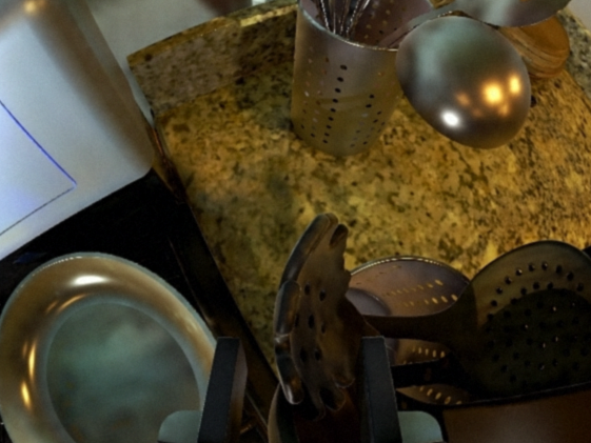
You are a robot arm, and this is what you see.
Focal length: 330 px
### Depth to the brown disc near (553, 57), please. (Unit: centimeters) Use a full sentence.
The brown disc near (553, 57) is at a depth of 38.1 centimeters.

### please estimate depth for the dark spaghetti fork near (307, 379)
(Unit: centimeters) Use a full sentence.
From where the picture was taken, the dark spaghetti fork near (307, 379) is about 11.4 centimeters away.

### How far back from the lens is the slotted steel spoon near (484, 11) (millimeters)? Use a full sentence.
Measured from the camera, the slotted steel spoon near (484, 11) is 170 millimeters away.

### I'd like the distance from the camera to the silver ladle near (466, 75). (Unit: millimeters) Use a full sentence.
Along the camera's viewing axis, the silver ladle near (466, 75) is 139 millimeters out.

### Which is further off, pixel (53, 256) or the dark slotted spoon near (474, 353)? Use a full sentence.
Given pixel (53, 256) and the dark slotted spoon near (474, 353), the farther one from the lens is pixel (53, 256).

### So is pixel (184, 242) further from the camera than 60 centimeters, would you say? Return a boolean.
false

